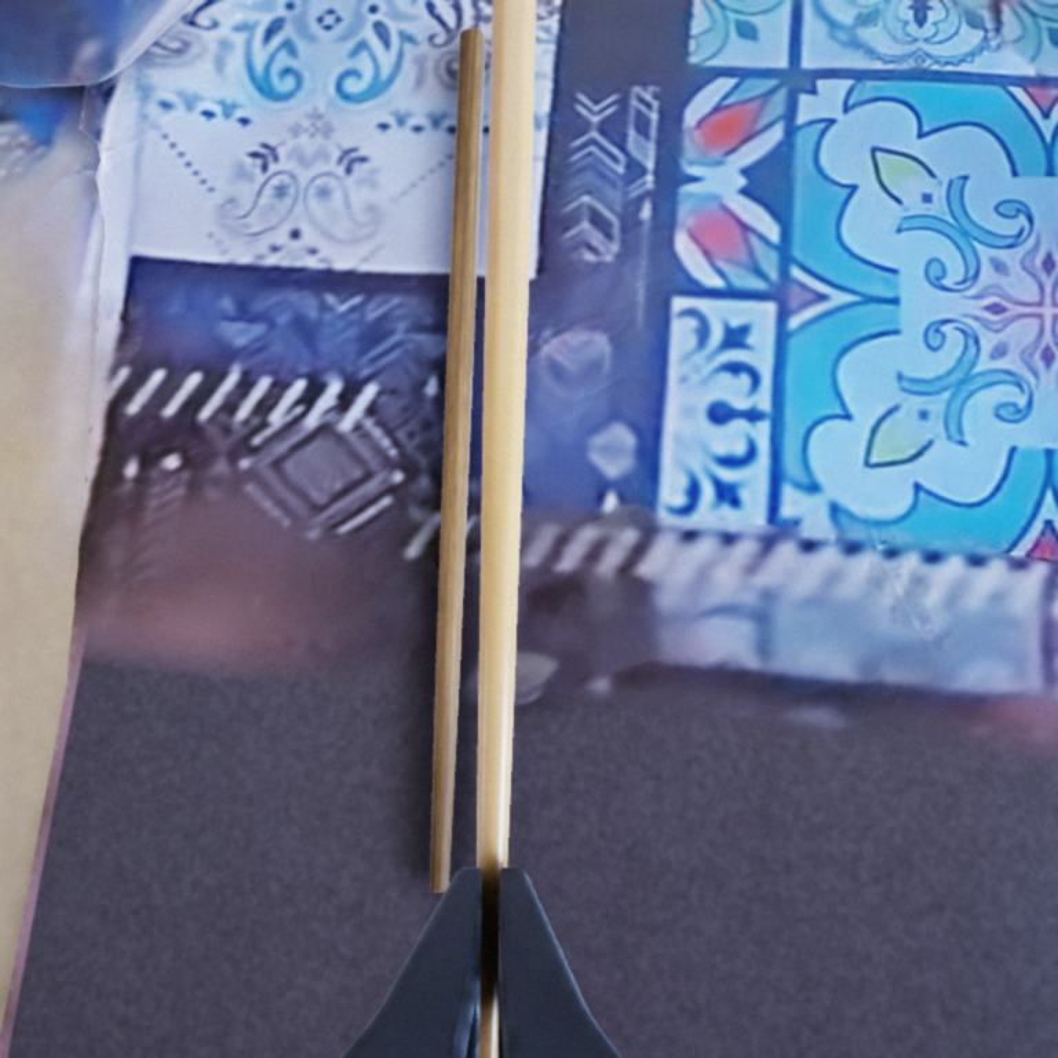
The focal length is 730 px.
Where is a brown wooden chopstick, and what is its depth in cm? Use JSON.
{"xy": [448, 627], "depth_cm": 18.8}
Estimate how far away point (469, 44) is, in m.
0.21
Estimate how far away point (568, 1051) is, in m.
0.06
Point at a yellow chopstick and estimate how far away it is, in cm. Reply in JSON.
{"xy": [510, 378], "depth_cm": 11.2}
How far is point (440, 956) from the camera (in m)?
0.08
